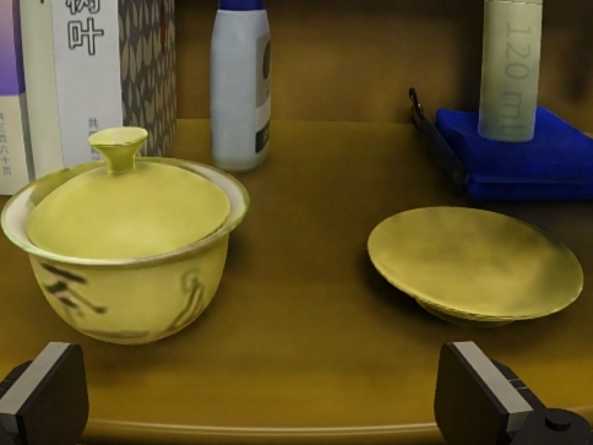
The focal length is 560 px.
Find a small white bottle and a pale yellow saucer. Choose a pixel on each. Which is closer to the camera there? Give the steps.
Small white bottle: pixel (250, 142), depth ≈ 35.8 cm
Pale yellow saucer: pixel (516, 281), depth ≈ 22.7 cm
Comparison: 22.7 < 35.8
Closer: pale yellow saucer
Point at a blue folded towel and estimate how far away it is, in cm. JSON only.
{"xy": [529, 174], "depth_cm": 31.9}
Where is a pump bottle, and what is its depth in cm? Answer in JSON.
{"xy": [502, 31], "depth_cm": 38.0}
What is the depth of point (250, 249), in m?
0.273
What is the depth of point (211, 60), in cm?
34.4
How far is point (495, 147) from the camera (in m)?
0.352
